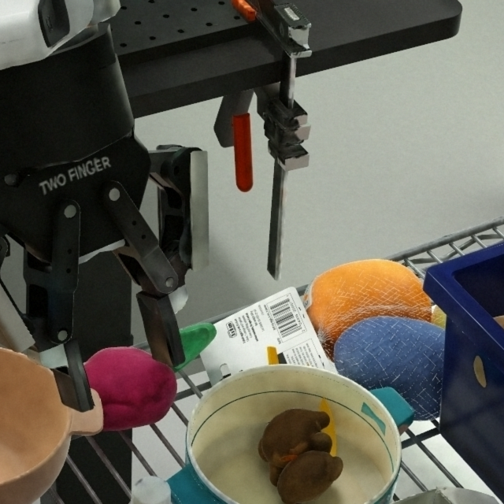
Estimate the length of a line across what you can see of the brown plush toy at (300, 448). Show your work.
Actual span: about 5.6 cm
Endpoints: (286, 410), (319, 496)
Span in the image = sqrt((319 - 286)^2 + (496 - 410)^2) = 92 px
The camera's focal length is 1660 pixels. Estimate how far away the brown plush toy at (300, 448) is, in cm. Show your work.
Depth = focal length * actual span / span in the image = 1660 * 5.6 / 92 = 101.0 cm
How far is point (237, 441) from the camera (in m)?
1.023
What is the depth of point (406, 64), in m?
2.750
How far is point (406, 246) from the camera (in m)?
2.375
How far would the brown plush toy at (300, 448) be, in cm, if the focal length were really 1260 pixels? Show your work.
Depth = focal length * actual span / span in the image = 1260 * 5.6 / 92 = 76.7 cm
